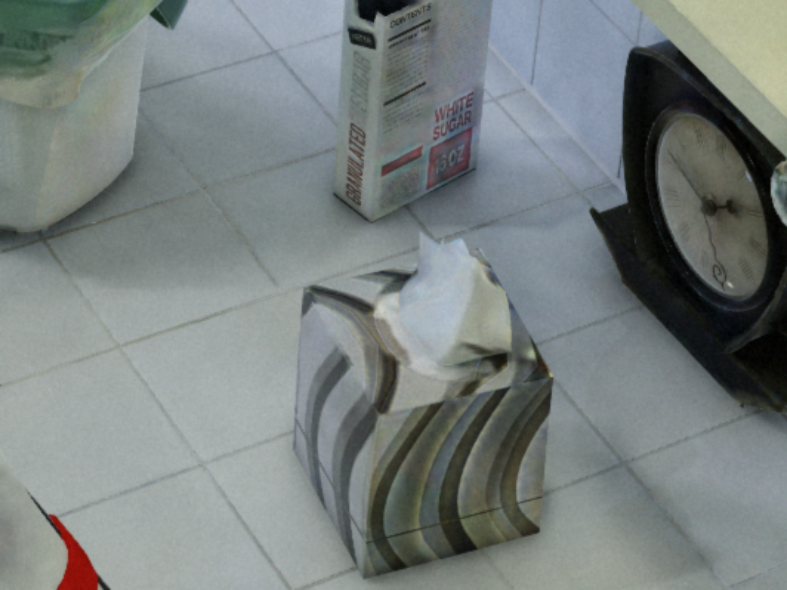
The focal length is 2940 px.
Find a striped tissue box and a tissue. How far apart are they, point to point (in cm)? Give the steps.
Striped tissue box: pixel (392, 408), depth ~ 159.2 cm
Tissue: pixel (435, 305), depth ~ 163.3 cm
Offset in the image plane ~ 5.6 cm
Depth offset = 163.3 - 159.2 = 4.1 cm
Straight-line distance = sqrt(offset in the image plane**2 + depth offset**2) = sqrt(5.6**2 + 4.1**2) = 6.9 cm
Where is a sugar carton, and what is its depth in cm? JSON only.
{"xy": [386, 73], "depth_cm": 184.4}
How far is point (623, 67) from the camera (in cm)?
192.7
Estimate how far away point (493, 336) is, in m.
1.617
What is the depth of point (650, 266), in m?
1.863
